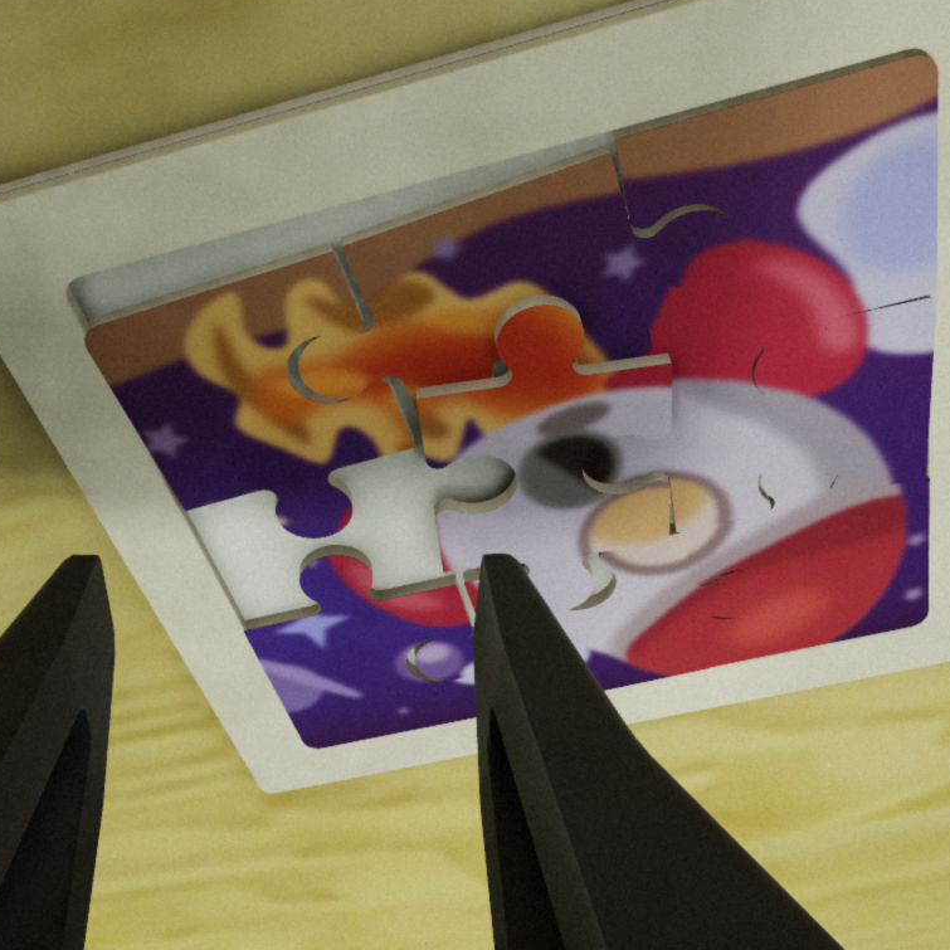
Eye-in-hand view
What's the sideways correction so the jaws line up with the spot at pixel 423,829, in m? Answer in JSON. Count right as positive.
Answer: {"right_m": 0.019}
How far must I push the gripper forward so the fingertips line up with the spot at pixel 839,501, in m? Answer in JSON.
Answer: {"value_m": 0.029}
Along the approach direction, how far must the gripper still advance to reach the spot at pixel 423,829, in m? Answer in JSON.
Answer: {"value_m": 0.031}
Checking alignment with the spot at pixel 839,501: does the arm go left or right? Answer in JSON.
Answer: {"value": "right"}
